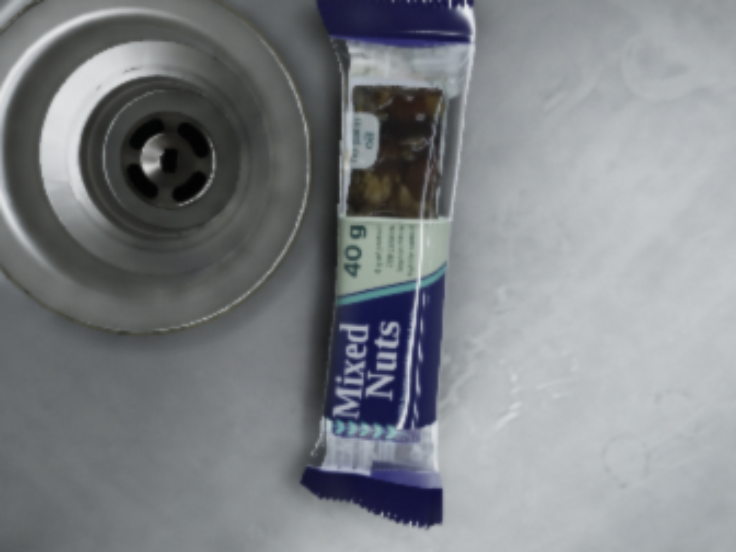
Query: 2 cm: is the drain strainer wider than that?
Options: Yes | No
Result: Yes
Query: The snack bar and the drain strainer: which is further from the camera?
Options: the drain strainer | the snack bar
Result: the drain strainer
